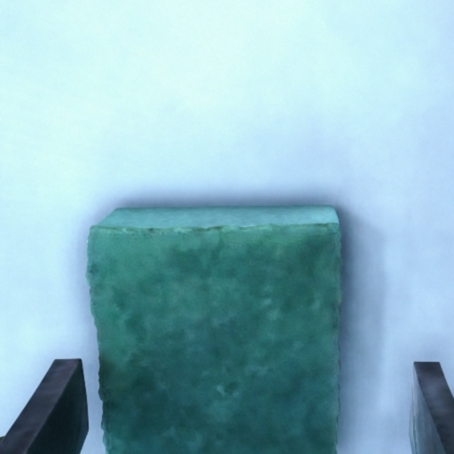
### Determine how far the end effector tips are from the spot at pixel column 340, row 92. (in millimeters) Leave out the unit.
77

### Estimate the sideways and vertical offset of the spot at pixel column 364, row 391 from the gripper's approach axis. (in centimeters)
right 3.3, down 1.6

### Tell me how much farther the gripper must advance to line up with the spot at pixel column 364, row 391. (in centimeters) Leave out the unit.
1.2

